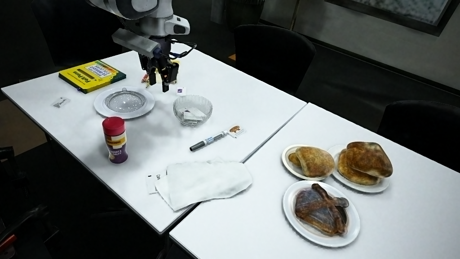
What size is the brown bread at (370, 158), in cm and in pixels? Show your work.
True size ≈ 11.7 cm
Edge pixels: (345, 156), (390, 161)
Size in pixels = √((390 − 345)² + (161 − 156)²) = 45 px
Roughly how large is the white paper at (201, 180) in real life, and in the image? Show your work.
True size ≈ 24.2 cm
Edge pixels: (158, 191), (247, 169)
Size in pixels = √((247 − 158)² + (191 − 169)²) = 92 px
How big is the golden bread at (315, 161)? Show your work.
True size ≈ 9.2 cm
Edge pixels: (300, 162), (334, 160)
Size in pixels = √((334 − 300)² + (162 − 160)²) = 34 px
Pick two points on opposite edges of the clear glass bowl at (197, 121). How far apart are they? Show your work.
True size ≈ 11.9 cm
Edge pixels: (173, 110), (211, 110)
Size in pixels = 211 − 173 = 38 px
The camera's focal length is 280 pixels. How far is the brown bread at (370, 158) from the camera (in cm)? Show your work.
Depth = focal length × true size ÷ size in pixels = 280 × 11.7 ÷ 45 = 72.8 cm
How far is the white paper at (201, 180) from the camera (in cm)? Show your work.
Depth = focal length × true size ÷ size in pixels = 280 × 24.2 ÷ 92 = 73.7 cm
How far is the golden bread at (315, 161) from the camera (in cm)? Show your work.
Depth = focal length × true size ÷ size in pixels = 280 × 9.2 ÷ 34 = 75.8 cm
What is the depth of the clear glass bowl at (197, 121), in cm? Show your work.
Depth = focal length × true size ÷ size in pixels = 280 × 11.9 ÷ 38 = 87.7 cm
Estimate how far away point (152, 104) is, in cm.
93.7
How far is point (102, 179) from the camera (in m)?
0.686
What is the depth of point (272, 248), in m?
0.606
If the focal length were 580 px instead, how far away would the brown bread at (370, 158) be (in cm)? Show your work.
Depth = focal length × true size ÷ size in pixels = 580 × 11.7 ÷ 45 = 150.8 cm
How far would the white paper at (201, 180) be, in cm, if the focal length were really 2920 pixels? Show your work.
Depth = focal length × true size ÷ size in pixels = 2920 × 24.2 ÷ 92 = 768.1 cm
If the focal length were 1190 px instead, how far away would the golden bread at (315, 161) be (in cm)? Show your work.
Depth = focal length × true size ÷ size in pixels = 1190 × 9.2 ÷ 34 = 322.0 cm
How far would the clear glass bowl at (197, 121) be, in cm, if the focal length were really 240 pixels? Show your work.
Depth = focal length × true size ÷ size in pixels = 240 × 11.9 ÷ 38 = 75.2 cm
